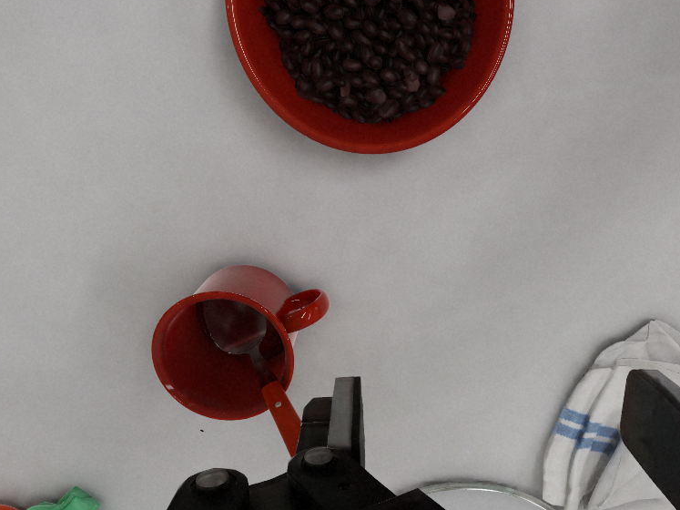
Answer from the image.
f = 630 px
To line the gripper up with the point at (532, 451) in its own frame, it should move 10.9 cm to the right and 20.4 cm down.
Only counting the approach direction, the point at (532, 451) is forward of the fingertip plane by 30.4 cm.
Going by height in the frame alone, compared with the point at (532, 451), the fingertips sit higher.
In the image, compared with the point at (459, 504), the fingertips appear higher.
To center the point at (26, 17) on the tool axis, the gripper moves 24.5 cm to the left and 12.6 cm up.
